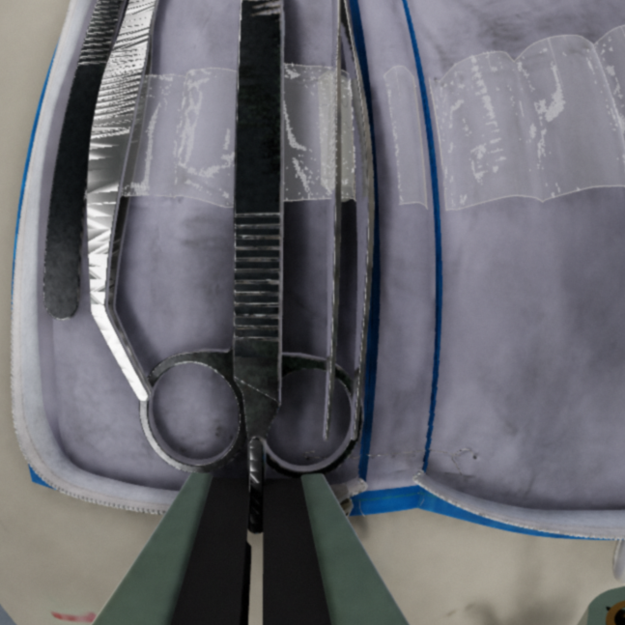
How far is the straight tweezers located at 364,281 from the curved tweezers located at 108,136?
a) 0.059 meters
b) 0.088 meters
a
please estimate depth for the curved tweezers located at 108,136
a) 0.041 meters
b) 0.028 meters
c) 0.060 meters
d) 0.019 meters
c
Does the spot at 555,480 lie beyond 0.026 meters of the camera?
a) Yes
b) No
a
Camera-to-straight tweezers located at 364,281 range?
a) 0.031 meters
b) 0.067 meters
b
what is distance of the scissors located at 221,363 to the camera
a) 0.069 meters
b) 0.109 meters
a
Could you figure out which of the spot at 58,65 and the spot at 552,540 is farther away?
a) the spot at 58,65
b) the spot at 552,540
b
